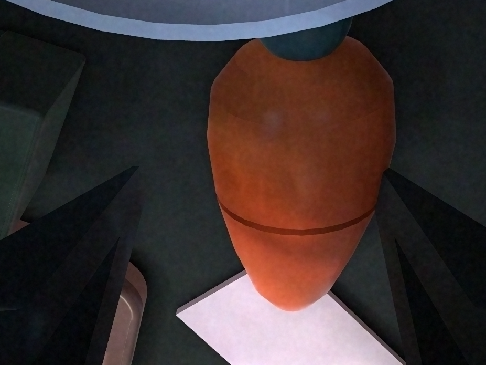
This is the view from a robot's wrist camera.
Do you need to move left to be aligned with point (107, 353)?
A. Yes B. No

A.

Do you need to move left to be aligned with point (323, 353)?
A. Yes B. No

B.

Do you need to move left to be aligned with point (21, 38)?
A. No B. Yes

B.

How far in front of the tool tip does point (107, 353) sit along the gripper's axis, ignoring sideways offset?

1.4 cm

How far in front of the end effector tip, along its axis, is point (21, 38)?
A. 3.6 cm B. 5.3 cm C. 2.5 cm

C.

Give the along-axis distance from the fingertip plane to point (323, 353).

1.8 cm

